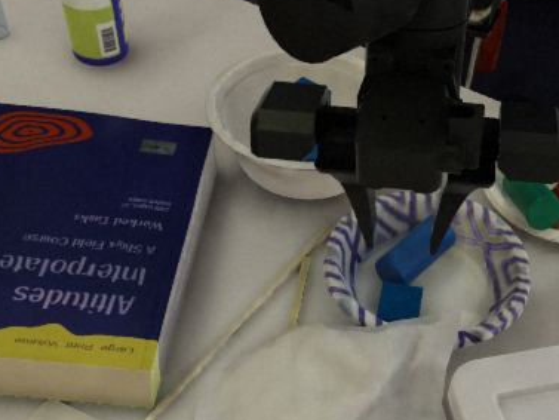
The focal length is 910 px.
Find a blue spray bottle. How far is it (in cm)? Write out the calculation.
Position in the image: (100, 36)
Edge pixels: (67, 24), (124, 14)
Size in pixels = √((124 - 67)² + (24 - 14)²) = 58 px
Actual size ≈ 4.9 cm
Depth = focal length × actual size / size in pixels = 910 × 4.9 / 58 = 76.9 cm
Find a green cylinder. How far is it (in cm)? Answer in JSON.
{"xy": [544, 214], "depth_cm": 69.5}
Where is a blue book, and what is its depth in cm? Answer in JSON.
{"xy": [20, 230], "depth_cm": 62.1}
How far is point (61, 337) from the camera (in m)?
0.567
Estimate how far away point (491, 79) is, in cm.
212.4
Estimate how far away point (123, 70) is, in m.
0.815
